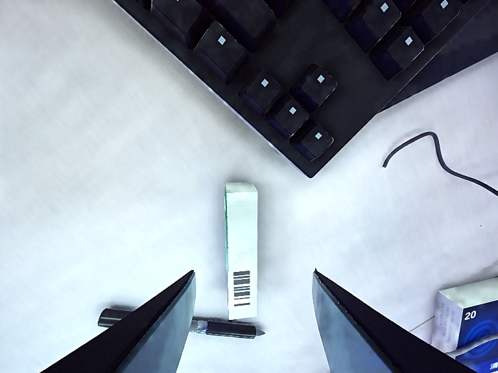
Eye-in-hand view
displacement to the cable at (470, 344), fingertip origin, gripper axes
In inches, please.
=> Right 7.9 inches, then down 4.8 inches, then forward 3.0 inches
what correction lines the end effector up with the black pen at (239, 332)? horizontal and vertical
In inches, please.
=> Left 0.4 inches, then down 3.7 inches
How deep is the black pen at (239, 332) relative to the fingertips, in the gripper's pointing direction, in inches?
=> 2.5 inches
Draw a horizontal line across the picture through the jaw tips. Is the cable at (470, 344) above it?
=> No
